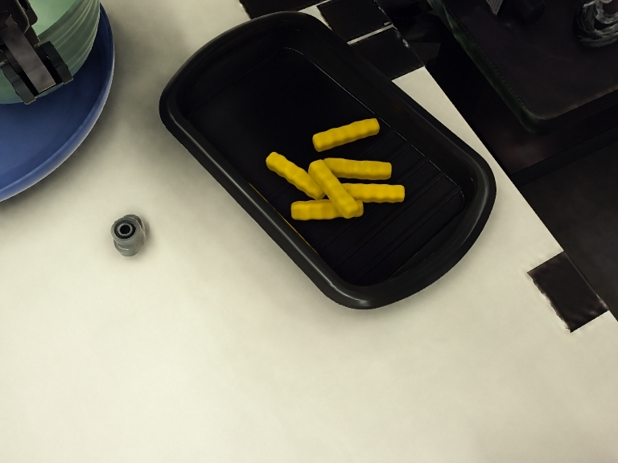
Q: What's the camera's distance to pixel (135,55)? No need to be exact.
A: approximately 19 inches
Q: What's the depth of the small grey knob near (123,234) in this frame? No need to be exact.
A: approximately 16 inches
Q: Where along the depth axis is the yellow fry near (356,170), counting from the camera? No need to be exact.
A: approximately 17 inches
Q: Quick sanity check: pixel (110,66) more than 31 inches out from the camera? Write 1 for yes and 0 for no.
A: 0
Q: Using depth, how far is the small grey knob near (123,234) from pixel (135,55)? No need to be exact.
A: approximately 7 inches
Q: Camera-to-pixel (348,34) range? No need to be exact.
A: approximately 19 inches
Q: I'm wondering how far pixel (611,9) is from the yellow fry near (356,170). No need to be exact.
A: approximately 13 inches
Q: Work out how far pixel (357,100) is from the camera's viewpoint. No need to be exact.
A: approximately 18 inches
